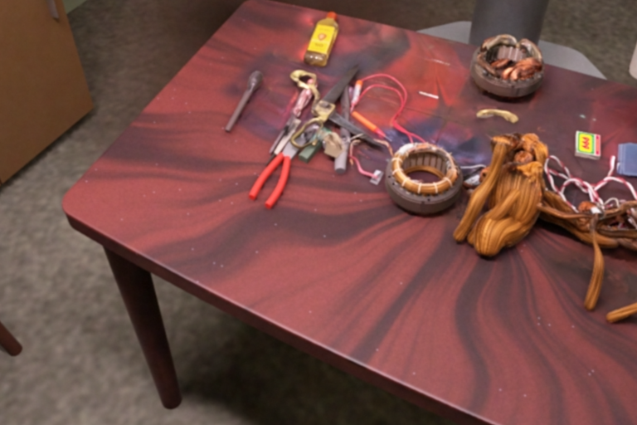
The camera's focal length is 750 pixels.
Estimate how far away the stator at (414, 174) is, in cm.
115.4
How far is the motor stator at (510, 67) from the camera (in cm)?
130.7
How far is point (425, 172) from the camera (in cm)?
121.0
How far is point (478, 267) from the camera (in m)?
1.083
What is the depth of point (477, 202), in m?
1.080
